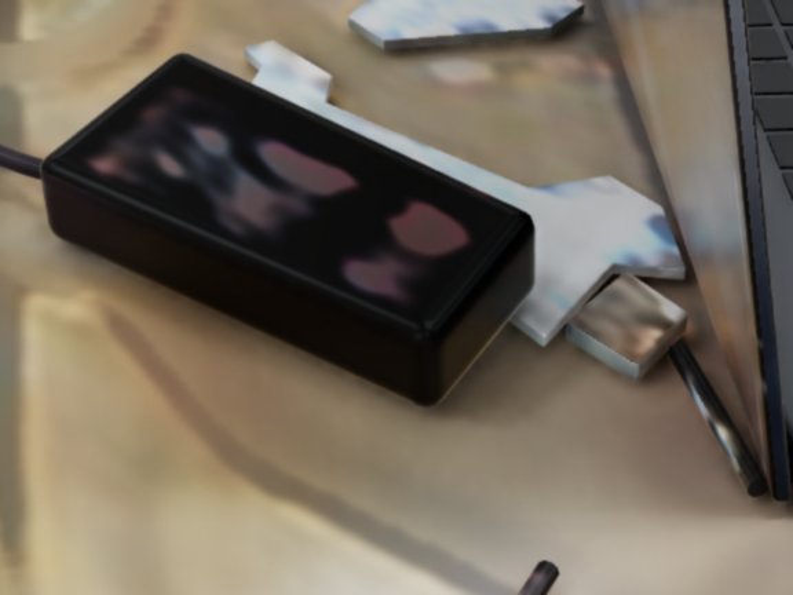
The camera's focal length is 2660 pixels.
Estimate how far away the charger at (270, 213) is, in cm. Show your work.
True span ≈ 13.3 cm
Endpoints: (82, 126), (504, 323)
Span in pixels = √((504 - 82)² + (323 - 126)²) = 466 px
Distance = focal length × true span / span in pixels = 2660 × 13.3 / 466 = 75.9 cm
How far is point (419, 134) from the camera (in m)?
0.81
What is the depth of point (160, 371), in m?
0.71
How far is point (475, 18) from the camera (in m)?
0.85
